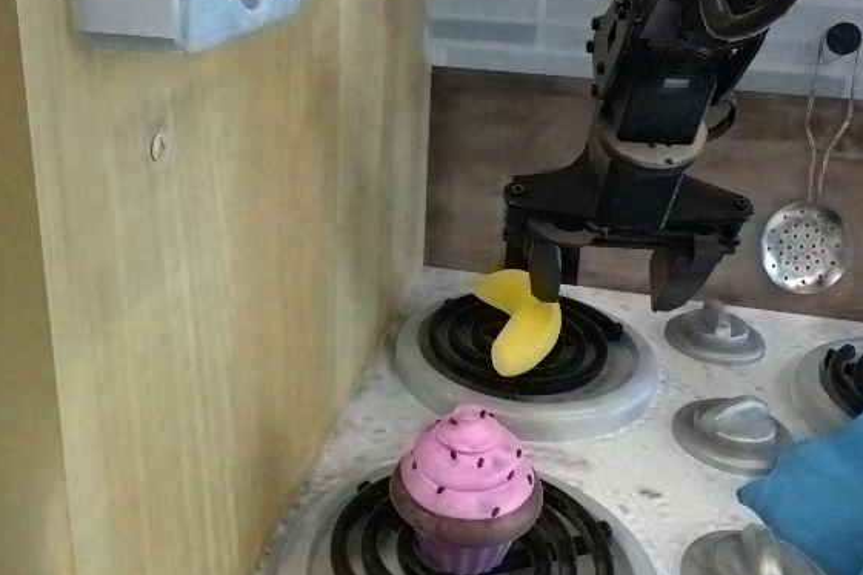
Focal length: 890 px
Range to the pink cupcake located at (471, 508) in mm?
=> ~281 millimetres
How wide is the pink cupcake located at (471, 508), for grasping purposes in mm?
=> ~43 millimetres
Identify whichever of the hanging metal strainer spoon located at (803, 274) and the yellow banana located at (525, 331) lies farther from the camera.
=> The hanging metal strainer spoon
